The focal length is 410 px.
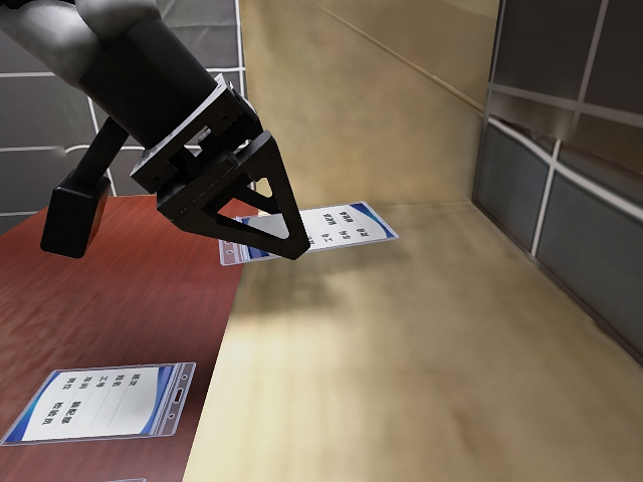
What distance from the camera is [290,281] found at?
262mm

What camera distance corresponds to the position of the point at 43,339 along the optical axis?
374mm

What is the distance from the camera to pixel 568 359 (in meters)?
0.189

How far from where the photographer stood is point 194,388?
12.50 inches

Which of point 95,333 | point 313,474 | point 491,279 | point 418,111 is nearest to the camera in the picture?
point 313,474

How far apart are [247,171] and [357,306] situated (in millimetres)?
98

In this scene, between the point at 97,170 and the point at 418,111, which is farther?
the point at 418,111

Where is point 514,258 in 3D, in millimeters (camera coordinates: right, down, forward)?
(132, 12, 276)

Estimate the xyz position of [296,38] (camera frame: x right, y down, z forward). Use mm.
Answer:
(-19, -156, 313)

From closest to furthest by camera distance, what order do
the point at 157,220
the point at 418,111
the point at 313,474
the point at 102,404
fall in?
the point at 313,474 < the point at 102,404 < the point at 418,111 < the point at 157,220

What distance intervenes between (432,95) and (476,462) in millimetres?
276

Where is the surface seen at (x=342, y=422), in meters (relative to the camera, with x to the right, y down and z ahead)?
(0.008, 0.073, 0.163)

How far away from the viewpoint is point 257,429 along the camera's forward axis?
162mm

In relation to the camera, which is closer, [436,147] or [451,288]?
[451,288]

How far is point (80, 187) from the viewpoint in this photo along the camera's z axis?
9.04 inches

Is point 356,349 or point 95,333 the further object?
point 95,333

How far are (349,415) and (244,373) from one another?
5.4 cm

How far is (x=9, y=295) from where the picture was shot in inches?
17.40

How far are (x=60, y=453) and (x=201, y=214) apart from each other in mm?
201

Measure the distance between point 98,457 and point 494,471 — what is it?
0.814ft

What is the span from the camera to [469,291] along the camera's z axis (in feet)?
0.797

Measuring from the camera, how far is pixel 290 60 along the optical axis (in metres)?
0.319

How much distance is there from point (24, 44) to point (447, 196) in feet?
1.047
